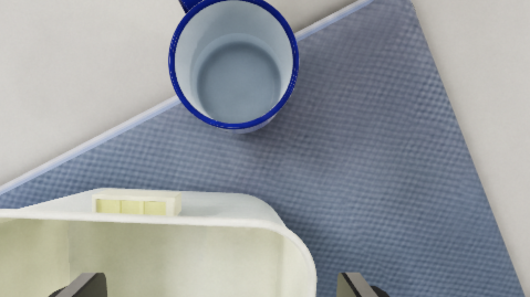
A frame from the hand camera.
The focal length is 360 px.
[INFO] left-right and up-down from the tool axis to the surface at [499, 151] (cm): right 23.2 / up 4.1
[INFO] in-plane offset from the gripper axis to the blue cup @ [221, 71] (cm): left 1.0 / up 10.5
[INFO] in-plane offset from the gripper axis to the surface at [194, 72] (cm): left 2.9 / up 10.1
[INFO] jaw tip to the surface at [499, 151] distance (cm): 30.2
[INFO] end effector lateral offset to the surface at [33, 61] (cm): left 17.0
